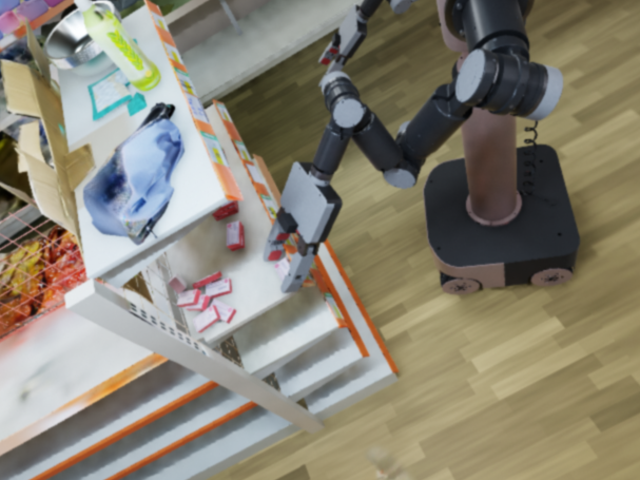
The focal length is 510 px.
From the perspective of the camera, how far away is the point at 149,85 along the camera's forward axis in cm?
107.2

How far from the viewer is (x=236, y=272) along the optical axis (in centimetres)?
123.6

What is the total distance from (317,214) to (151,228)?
12.42 inches

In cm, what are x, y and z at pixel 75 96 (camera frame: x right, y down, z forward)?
(-58.3, -34.2, 117.7)

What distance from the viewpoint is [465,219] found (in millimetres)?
1920

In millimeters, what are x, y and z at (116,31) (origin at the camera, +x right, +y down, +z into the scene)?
(-397, -407, 968)

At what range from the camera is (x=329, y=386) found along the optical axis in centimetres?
191.3

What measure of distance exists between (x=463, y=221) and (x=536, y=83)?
3.537ft

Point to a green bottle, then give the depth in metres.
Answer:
[146, 75], 1.053 metres

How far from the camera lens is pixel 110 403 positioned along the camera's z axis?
155.1 cm

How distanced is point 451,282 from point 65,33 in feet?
4.882

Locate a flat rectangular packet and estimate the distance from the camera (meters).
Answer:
[99,94], 1.126 meters

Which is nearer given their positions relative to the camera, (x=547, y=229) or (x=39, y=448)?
(x=39, y=448)

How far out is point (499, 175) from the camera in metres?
1.641

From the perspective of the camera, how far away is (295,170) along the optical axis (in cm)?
104.4

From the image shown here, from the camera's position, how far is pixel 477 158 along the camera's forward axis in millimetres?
1589

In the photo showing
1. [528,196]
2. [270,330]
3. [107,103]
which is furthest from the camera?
[528,196]

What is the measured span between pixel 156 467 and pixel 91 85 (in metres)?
1.501
